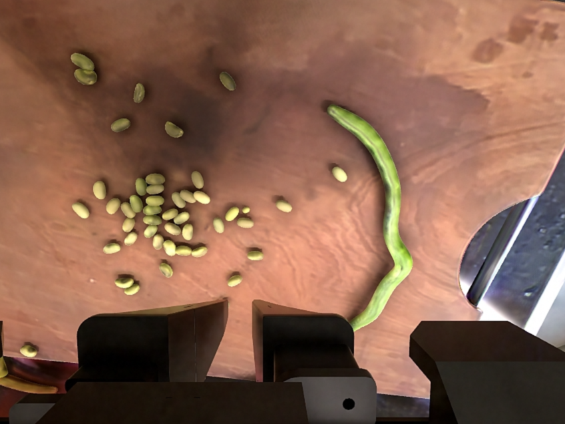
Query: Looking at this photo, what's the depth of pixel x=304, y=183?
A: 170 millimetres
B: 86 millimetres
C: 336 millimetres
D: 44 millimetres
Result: A
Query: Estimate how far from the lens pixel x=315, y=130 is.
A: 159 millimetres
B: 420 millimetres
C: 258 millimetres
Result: A
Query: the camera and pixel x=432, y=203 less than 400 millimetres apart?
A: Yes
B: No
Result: A
